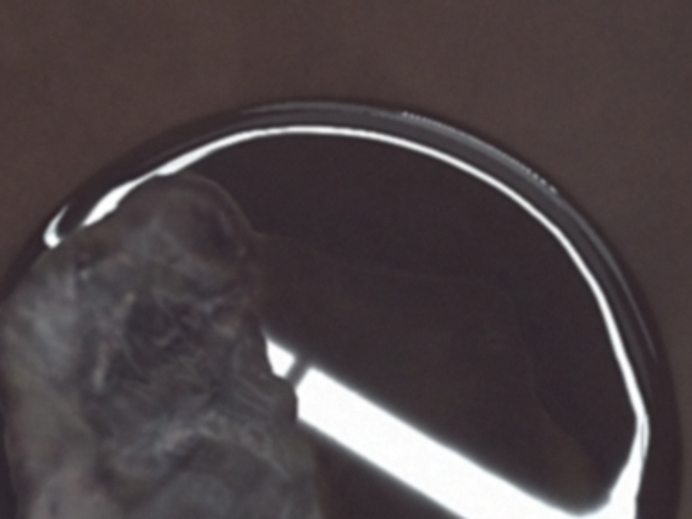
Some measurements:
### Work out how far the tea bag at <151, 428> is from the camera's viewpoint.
It's roughly 9.0 cm from the lens.

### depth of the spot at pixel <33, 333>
About 9.1 cm.

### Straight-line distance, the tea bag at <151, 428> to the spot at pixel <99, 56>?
Around 3.1 cm.

